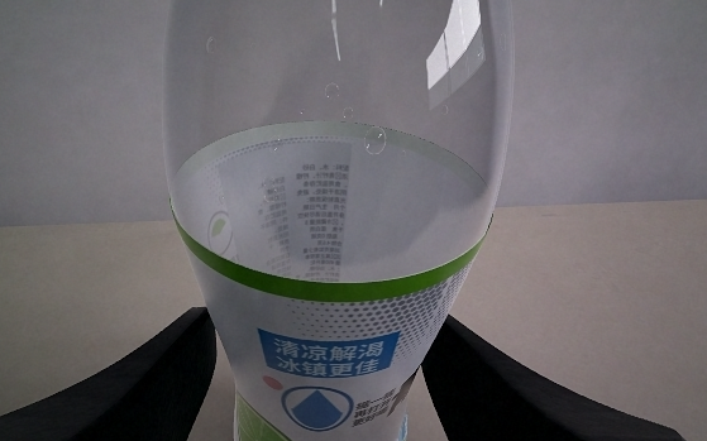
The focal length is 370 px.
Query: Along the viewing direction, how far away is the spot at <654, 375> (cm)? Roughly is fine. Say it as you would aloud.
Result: twenty-one centimetres
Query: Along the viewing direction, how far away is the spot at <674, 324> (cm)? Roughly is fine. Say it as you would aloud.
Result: twenty-four centimetres
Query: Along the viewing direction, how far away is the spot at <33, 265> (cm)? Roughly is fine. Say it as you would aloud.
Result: twenty-four centimetres
